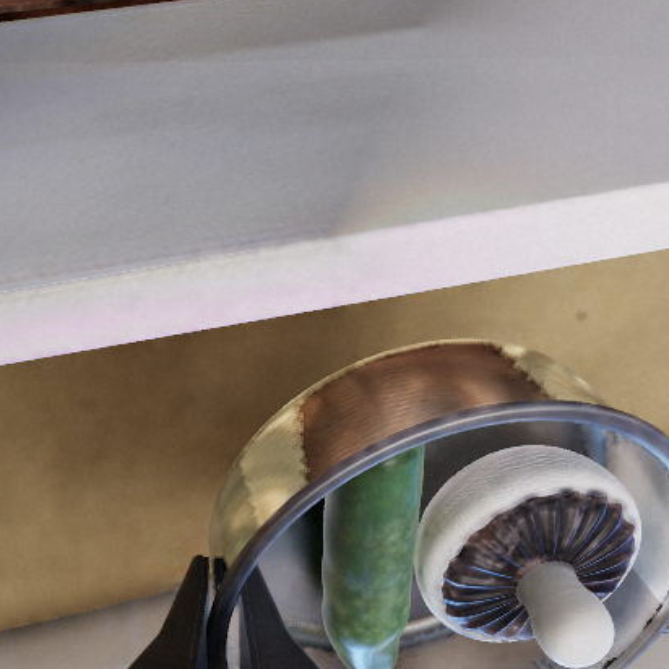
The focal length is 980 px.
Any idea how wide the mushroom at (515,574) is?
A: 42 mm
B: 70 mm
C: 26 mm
A: 42 mm
